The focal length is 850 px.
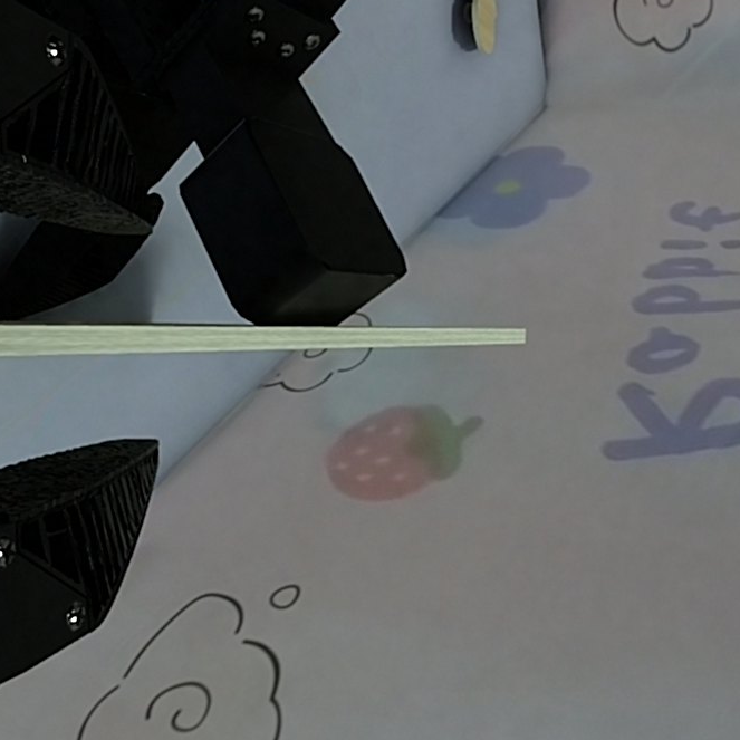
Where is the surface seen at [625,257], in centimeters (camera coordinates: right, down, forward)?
(16.3, -7.2, 53.3)

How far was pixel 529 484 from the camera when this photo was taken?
0.40m

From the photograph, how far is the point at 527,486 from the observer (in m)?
0.40

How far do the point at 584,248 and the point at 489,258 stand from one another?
6.5cm

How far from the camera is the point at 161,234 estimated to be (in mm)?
460

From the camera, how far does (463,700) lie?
1.056 feet

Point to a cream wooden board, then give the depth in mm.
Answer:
(232, 337), 207 mm

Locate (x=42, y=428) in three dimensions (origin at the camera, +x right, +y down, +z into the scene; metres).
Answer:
(-0.160, 0.029, 0.434)

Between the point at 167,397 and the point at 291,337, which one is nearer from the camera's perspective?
the point at 291,337

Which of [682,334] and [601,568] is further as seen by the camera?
[682,334]

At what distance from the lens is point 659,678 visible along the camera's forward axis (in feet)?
0.99

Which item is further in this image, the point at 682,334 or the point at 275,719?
the point at 682,334

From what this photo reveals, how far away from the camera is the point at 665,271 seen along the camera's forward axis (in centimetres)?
50.7

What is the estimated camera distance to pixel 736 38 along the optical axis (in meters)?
0.60

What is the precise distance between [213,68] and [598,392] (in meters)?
0.28

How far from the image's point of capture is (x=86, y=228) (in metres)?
0.19

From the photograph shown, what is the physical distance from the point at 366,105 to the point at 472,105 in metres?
0.13

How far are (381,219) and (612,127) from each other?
0.50 metres
